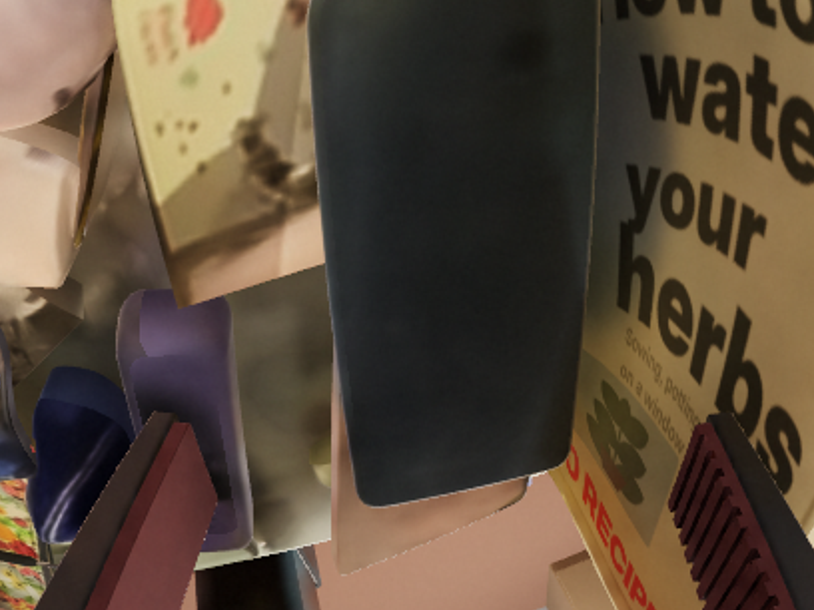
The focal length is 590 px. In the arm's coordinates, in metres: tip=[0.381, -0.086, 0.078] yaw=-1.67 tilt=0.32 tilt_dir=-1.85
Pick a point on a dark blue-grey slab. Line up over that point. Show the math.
Dark blue-grey slab: at (509, 50)
Where the gripper would land: (408, 344)
Offset right in the image ≈ 0.023 m
Offset up in the image ≈ 0.062 m
Image right, in the arm's axes = (cos(yaw), sin(yaw)) = (cos(-1.67), sin(-1.67)) = (-0.099, -0.995)
Image up, in the arm's axes = (-sin(yaw), cos(yaw)) = (0.995, -0.099)
Move = offset right × image right + offset up × image up = 0.023 × (-0.099, -0.995) + 0.062 × (0.995, -0.099) = (0.059, -0.029) m
Target = tip + move = (0.381, -0.086) + (0.059, -0.029) = (0.440, -0.115) m
Length of the move = √(0.059² + (-0.029)²) = 0.066 m
Lined up to begin with (within 0.02 m)? 0.066 ≥ 0.02, so no
